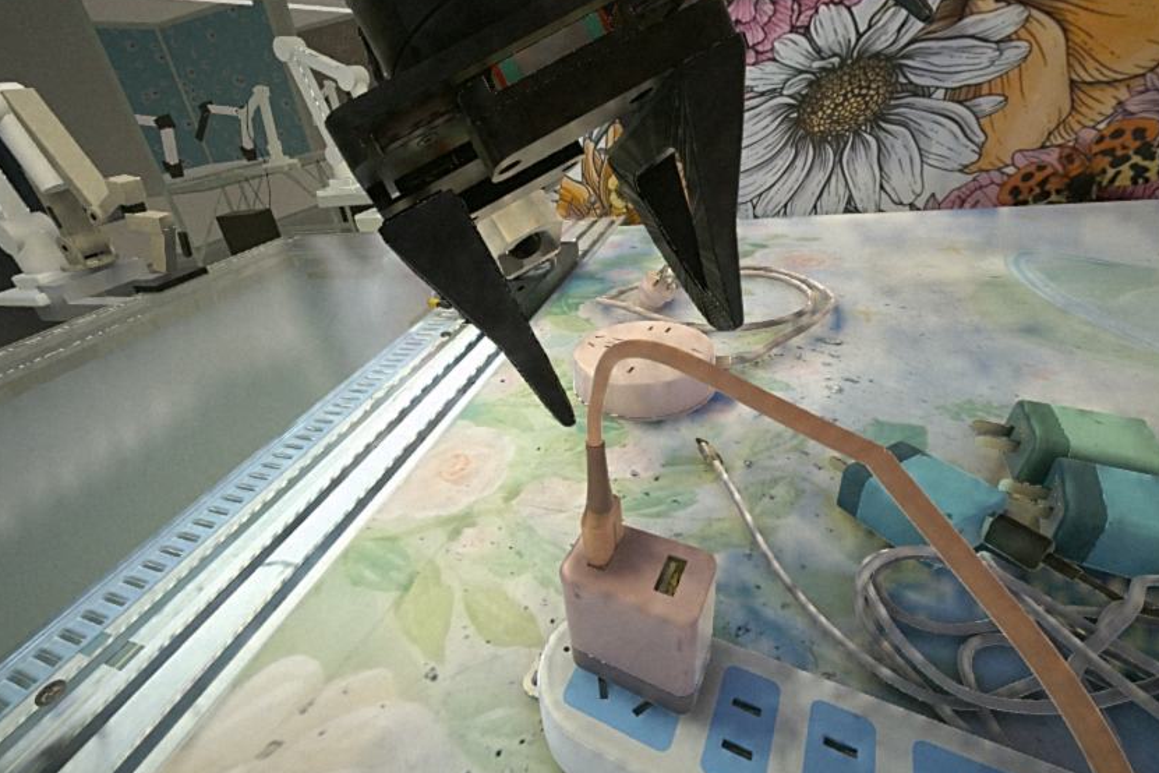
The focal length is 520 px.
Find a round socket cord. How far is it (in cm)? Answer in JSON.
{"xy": [774, 272], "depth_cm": 50.9}
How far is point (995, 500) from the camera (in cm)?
20.7
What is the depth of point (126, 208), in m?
0.750
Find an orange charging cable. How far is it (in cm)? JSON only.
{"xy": [1038, 650], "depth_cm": 6.7}
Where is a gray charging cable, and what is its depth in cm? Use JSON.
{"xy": [1087, 645], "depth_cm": 15.3}
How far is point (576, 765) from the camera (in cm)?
15.8
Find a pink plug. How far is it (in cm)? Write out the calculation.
Pixel: (639, 624)
Opposite edges: (563, 561), (715, 592)
Size in pixels = sqrt((715 - 563)^2 + (592 - 561)^2) = 155 px
True size ≈ 4.2 cm
Depth = focal length * true size / size in pixels = 520 * 4.2 / 155 = 14.1 cm
